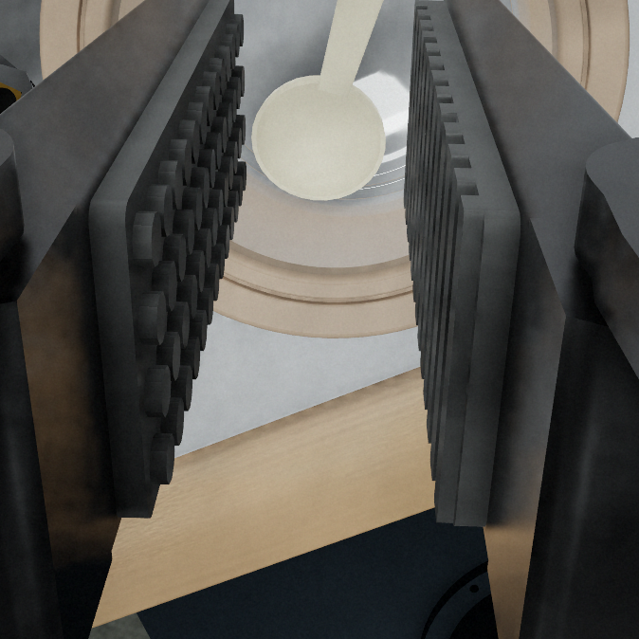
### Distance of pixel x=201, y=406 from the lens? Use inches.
Roughly 10.0 inches.

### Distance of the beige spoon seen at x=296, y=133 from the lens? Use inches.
Roughly 8.7 inches.

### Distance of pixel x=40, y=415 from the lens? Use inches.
Roughly 1.8 inches.

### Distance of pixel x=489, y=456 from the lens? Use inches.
Roughly 2.4 inches.

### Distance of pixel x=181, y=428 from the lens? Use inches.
Roughly 2.7 inches.

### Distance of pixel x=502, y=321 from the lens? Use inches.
Roughly 2.2 inches.

